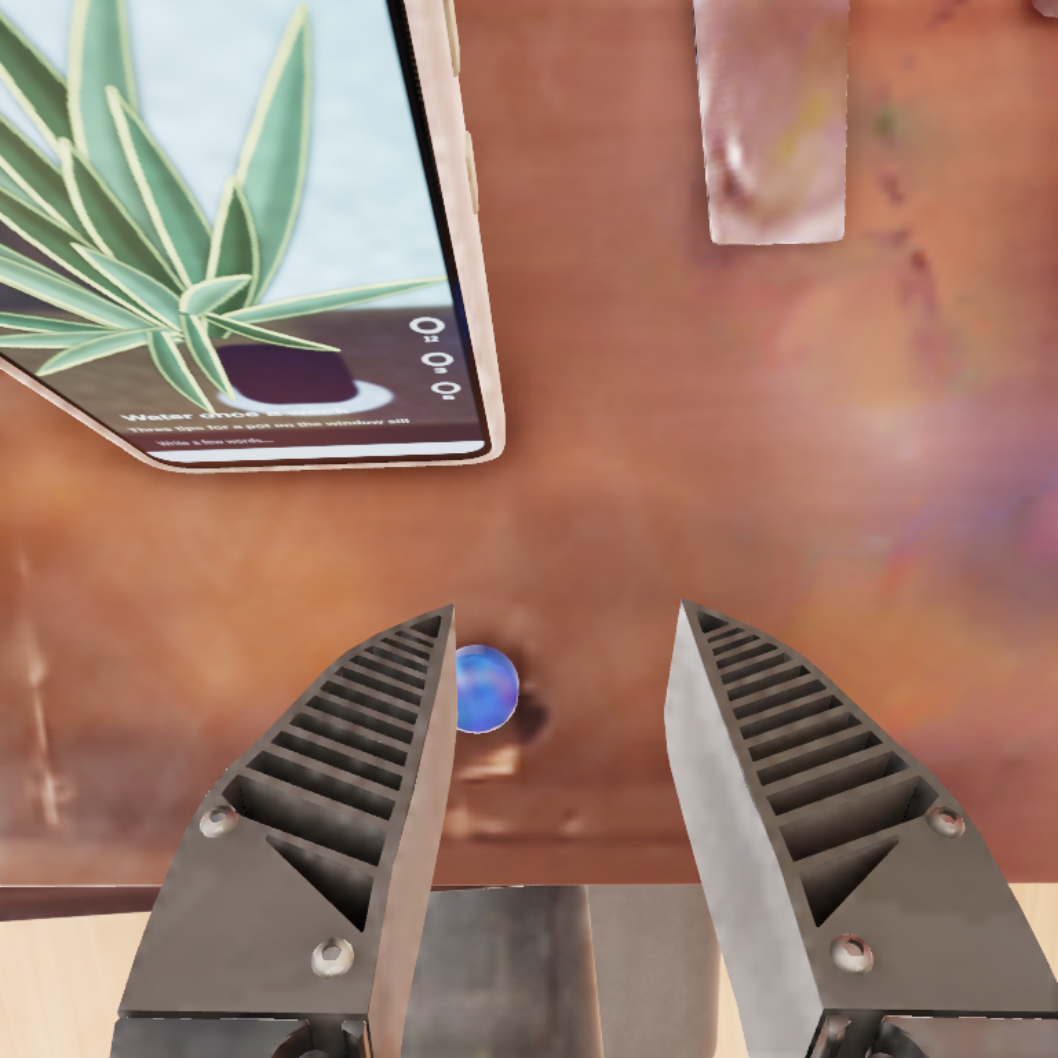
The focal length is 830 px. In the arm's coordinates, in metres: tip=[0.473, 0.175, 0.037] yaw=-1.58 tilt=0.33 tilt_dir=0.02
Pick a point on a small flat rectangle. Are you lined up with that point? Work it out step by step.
Small flat rectangle: at (744, 75)
Going straight down, the gripper lands at: (554, 564)
Gap right in the picture ≈ 0.038 m
Gap up in the picture ≈ 0.104 m
Picture right, in the arm's axes = (cos(yaw), sin(yaw)) = (cos(-1.58), sin(-1.58)) = (-0.009, -1.000)
Picture up, in the arm's axes = (-sin(yaw), cos(yaw)) = (1.000, -0.009)
Move = gap right × picture right + gap up × picture up = 0.038 × (-0.009, -1.000) + 0.104 × (1.000, -0.009) = (0.104, -0.039) m
Goal = tip + move = (0.473, 0.175) + (0.104, -0.039) = (0.577, 0.136) m
Distance to move = √(0.104² + (-0.039)²) = 0.111 m
Lined up (within 0.02 m)? 0.111 ≥ 0.02, so no
